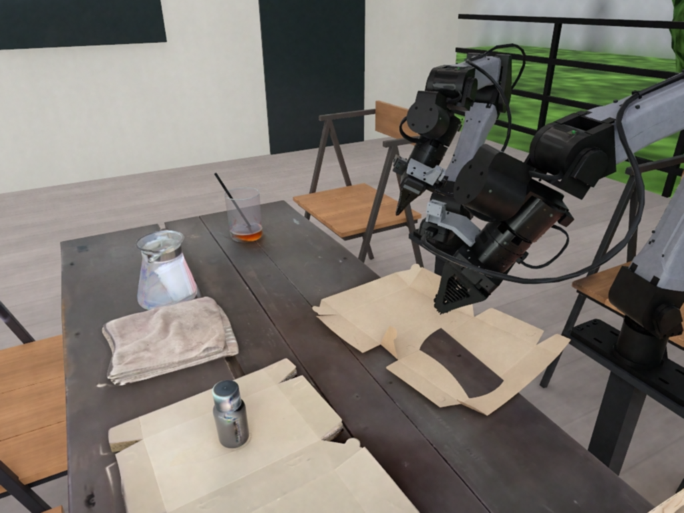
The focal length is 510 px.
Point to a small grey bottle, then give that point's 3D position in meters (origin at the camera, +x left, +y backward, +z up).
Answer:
(230, 426), at (0.138, -0.624, -0.209)

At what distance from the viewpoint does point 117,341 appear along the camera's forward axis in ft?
2.794

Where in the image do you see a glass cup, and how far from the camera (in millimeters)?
(240, 206), 1171 millimeters

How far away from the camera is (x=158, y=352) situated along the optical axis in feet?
2.702

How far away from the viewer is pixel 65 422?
3.395ft

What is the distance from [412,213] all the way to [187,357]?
1.345m

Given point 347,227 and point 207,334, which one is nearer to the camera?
point 207,334

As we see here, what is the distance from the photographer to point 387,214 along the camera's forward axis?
199.6cm

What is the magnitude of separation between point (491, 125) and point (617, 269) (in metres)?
0.774

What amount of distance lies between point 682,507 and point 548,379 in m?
1.265

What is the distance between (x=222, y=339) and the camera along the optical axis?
84.8 cm

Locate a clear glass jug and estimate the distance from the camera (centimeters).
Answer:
(178,283), 94.9 centimeters

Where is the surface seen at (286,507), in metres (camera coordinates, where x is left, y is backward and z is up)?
(0.062, -0.570, -0.282)

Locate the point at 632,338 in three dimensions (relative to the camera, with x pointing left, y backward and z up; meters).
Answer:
(-0.429, -0.750, -0.121)

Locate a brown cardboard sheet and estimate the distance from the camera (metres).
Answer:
(497, 343), 0.853 metres

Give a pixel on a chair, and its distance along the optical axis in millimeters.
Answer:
(332,206), 2078 millimeters

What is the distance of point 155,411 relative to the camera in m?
0.702

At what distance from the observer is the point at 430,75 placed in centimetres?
91.1

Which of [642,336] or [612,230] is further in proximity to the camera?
[612,230]

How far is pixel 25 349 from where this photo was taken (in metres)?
1.252

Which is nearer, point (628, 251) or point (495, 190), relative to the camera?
point (495, 190)

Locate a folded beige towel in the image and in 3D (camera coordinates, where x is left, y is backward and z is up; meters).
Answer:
[145, 346], at (0.324, -0.839, -0.149)

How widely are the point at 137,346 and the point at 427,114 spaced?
2.009ft
